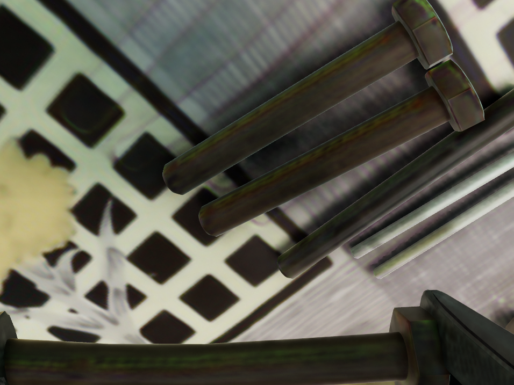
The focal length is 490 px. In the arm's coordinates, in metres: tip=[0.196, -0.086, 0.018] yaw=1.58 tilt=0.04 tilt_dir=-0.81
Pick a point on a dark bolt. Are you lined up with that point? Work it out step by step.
Dark bolt: at (363, 213)
Spot straight below the gripper: (218, 230)
Offset right in the image ≈ 0.038 m
Offset up in the image ≈ 0.003 m
Image right, in the arm's axes = (cos(yaw), sin(yaw)) = (cos(1.58), sin(1.58)) = (-0.009, 1.000)
Image up, in the arm's axes = (-sin(yaw), cos(yaw)) = (-1.000, -0.009)
Move = offset right × image right + offset up × image up = 0.038 × (-0.009, 1.000) + 0.003 × (-1.000, -0.009) = (-0.003, 0.038) m
Goal = tip + move = (0.196, -0.086) + (-0.003, 0.038) = (0.193, -0.048) m
Length of the move = √((-0.003)² + 0.038²) = 0.038 m
Lined up (within 0.02 m)? 0.038 ≥ 0.02, so no
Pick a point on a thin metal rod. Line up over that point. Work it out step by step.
Thin metal rod: at (359, 248)
Spot straight below the gripper: (218, 230)
Offset right in the image ≈ 0.040 m
Offset up in the image ≈ -0.012 m
Image right, in the arm's axes = (cos(yaw), sin(yaw)) = (cos(1.58), sin(1.58)) = (-0.009, 1.000)
Image up, in the arm's axes = (-sin(yaw), cos(yaw)) = (-1.000, -0.009)
Move = offset right × image right + offset up × image up = 0.040 × (-0.009, 1.000) + (-0.012) × (-1.000, -0.009) = (0.012, 0.040) m
Goal = tip + move = (0.196, -0.086) + (0.012, 0.040) = (0.208, -0.046) m
Length of the move = √(0.012² + 0.040²) = 0.042 m
Lined up before the move (within 0.02 m)? 0.042 ≥ 0.02, so no
